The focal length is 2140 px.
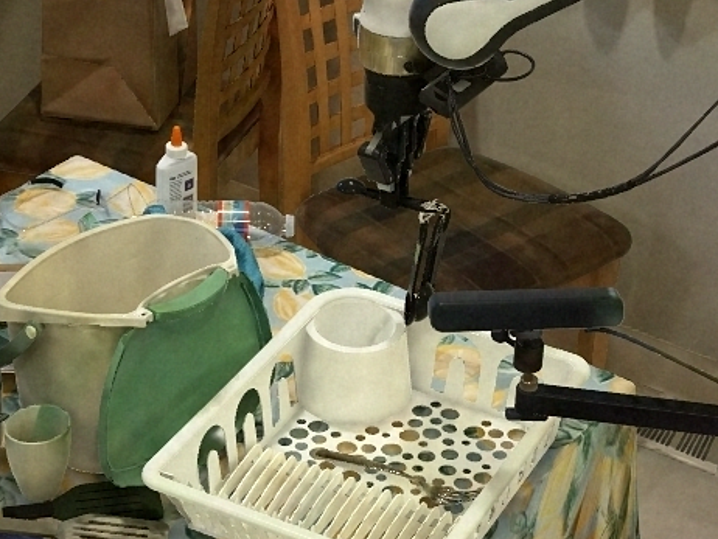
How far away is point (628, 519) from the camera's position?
2.73 meters

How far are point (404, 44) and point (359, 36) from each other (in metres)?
0.06

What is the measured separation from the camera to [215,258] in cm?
247.0

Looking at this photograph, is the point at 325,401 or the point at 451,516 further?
the point at 325,401

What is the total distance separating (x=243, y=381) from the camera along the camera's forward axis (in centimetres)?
241.7

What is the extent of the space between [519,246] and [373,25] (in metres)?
1.19

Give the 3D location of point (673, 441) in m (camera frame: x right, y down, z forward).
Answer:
(0.556, 0.305, 3.778)

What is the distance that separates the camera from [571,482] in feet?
8.39

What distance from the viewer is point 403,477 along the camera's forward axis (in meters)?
2.45

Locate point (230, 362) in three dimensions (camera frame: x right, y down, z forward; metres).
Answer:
(-0.149, 0.109, 2.498)

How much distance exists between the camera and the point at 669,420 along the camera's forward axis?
6.395ft

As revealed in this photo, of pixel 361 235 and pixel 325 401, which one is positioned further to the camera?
pixel 361 235

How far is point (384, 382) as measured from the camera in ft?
8.26

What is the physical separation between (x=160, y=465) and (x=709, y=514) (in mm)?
1574

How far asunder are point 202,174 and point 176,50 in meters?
0.27

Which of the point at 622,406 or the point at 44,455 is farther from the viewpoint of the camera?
the point at 44,455

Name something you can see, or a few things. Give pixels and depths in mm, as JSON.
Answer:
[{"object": "brown paper container", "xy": [106, 3], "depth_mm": 3639}, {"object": "white plastic container", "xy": [358, 389], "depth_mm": 2508}]

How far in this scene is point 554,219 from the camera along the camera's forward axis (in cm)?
353.1
